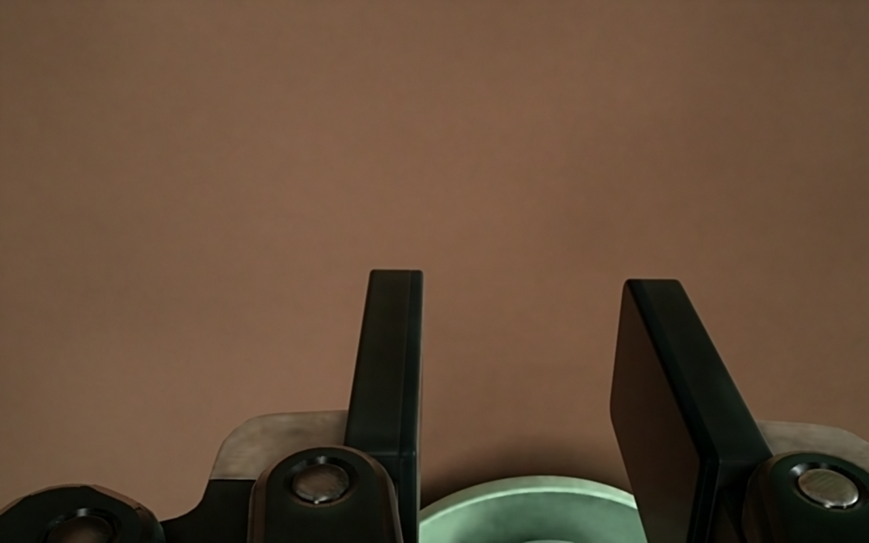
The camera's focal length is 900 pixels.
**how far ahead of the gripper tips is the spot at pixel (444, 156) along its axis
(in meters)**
0.231

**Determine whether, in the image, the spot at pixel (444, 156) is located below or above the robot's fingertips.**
Above

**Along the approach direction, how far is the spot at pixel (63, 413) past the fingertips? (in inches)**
8.8

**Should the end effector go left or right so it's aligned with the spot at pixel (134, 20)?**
left

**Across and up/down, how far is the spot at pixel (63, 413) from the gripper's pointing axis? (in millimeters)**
left 174, then down 172

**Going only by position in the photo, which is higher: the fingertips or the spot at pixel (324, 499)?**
The fingertips

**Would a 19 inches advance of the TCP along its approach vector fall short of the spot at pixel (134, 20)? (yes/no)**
No

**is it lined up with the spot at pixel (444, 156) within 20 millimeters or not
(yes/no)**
No

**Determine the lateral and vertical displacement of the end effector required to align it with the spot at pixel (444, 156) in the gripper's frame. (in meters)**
left 0.008, then down 0.057

